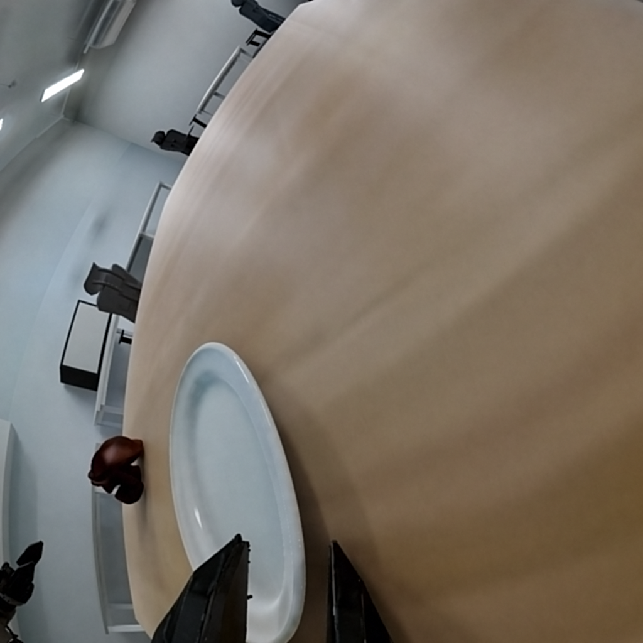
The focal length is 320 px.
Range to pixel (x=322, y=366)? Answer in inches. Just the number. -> 5
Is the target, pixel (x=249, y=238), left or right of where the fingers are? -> left
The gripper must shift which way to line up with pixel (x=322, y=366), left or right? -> right
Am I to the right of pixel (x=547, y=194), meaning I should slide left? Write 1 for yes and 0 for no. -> 0
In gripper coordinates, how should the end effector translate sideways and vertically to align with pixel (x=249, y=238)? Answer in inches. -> left 2; up 3
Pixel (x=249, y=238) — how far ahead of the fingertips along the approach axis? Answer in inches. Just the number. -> 7
